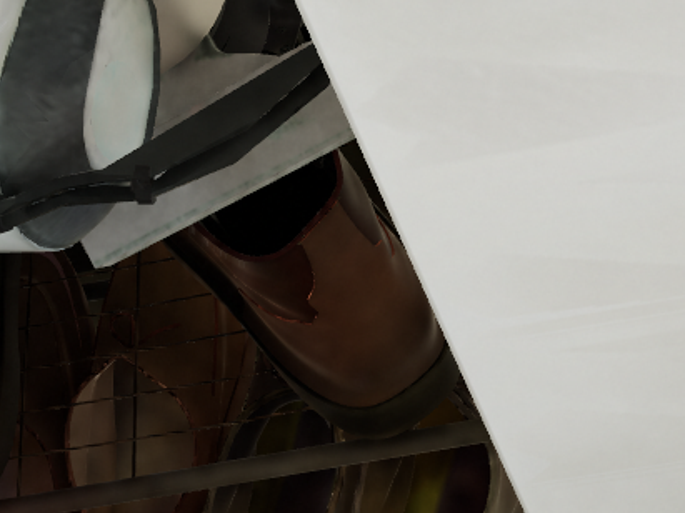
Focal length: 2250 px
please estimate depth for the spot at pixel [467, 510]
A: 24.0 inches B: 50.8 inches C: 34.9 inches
B
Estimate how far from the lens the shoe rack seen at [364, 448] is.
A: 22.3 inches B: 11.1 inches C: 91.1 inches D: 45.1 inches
D
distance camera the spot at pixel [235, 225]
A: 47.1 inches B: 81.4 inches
A
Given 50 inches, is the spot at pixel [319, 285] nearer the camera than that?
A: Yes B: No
A
